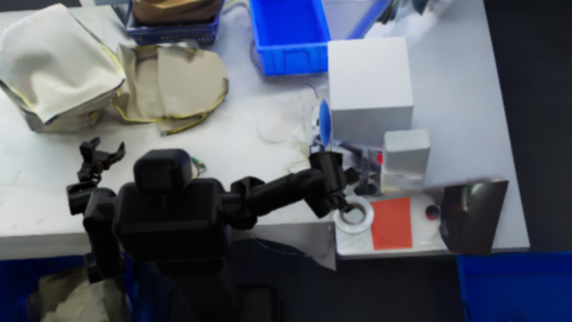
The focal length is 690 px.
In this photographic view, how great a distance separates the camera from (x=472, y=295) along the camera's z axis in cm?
305.0

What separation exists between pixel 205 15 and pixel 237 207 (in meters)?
1.229

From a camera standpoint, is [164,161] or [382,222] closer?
[164,161]

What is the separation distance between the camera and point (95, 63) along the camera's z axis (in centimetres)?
268.0

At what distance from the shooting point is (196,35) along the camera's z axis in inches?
119.01

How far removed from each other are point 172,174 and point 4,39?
115.7 cm

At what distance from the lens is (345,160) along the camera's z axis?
252.7 centimetres

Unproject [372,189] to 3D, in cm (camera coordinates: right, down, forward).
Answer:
(32.8, 10.7, 258.9)

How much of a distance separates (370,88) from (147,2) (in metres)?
1.161

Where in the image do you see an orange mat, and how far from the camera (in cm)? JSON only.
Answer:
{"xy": [384, 229], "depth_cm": 252.3}

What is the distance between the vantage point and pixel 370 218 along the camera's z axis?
8.046 feet

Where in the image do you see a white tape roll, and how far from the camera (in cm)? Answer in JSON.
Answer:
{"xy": [346, 228], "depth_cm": 243.7}

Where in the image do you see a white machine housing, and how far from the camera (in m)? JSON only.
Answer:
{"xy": [378, 78], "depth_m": 2.295}

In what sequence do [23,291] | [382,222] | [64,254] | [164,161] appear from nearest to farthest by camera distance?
1. [164,161]
2. [382,222]
3. [64,254]
4. [23,291]

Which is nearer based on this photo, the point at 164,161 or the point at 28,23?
the point at 164,161

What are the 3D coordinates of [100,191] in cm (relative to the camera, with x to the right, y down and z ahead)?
(-58.3, 9.5, 216.8)

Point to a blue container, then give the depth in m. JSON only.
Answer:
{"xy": [496, 303], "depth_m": 3.025}

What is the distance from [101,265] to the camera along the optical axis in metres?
2.247

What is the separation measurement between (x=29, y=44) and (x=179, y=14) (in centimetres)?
63.4

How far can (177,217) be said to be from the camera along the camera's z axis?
2.034 meters

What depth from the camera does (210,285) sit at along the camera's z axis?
242.8 centimetres
